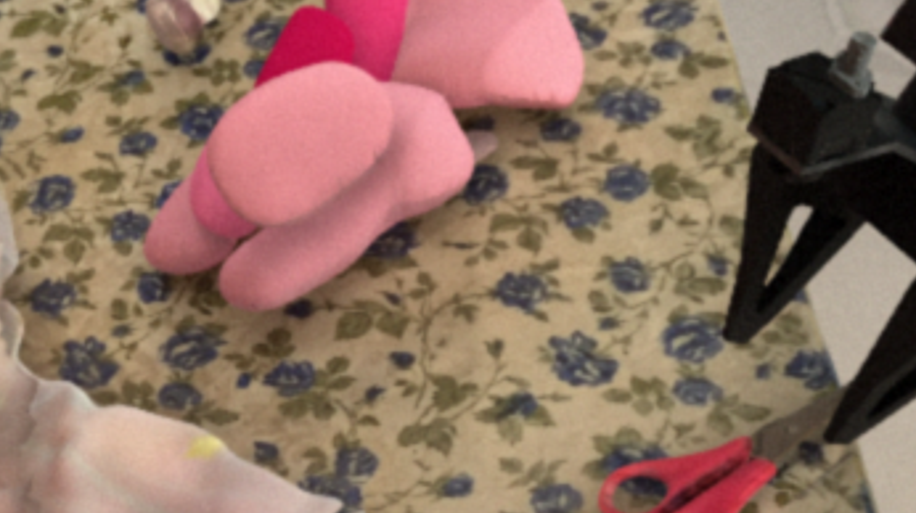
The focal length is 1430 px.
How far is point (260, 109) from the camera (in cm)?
58.4
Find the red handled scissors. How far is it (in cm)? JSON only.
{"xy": [700, 493], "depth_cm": 54.8}
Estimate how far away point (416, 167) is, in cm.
63.2
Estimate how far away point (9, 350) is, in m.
0.626
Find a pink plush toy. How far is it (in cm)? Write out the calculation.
Position in the image: (369, 83)
Opposite edges: (280, 32), (422, 213)
Apparent size = √((422 - 280)² + (213 - 32)²) = 230 px
Physical size ≈ 10.7 cm
Depth = focal length · physical size / apparent size = 1430 · 10.7 / 230 = 66.5 cm
